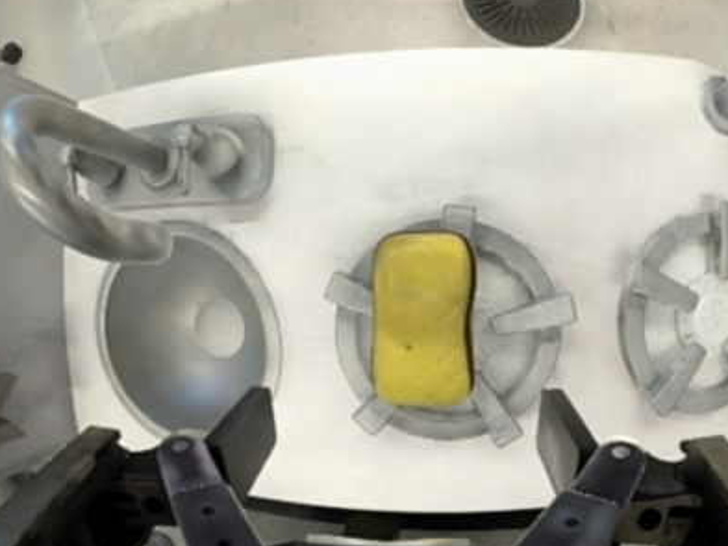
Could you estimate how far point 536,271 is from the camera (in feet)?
0.757

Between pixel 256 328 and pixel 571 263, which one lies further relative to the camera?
pixel 256 328

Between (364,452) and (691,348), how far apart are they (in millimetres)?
211

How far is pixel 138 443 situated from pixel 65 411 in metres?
0.077

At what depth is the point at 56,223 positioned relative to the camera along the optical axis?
5.16 inches

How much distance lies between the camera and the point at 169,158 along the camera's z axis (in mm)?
263

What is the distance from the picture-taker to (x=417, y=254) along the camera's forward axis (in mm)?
192

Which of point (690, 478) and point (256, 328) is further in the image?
point (256, 328)

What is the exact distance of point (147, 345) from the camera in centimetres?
33.5

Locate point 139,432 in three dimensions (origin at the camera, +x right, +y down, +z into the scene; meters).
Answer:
(-0.177, 0.127, 0.300)

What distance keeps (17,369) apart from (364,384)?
266mm

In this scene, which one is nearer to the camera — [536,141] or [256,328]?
[536,141]

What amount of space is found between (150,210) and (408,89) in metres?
0.199

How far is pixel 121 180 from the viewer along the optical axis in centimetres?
27.9

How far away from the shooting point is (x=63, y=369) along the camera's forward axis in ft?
1.012

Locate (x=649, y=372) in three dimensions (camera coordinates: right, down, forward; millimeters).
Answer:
(167, 65, 218)

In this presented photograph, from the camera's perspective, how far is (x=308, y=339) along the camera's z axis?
0.884 feet

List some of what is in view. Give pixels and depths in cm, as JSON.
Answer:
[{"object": "tap spout", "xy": [91, 235], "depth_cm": 14.2}, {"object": "flat rectangular panel", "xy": [41, 459], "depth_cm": 26.9}, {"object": "tap knob", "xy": [204, 154], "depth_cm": 23.0}]
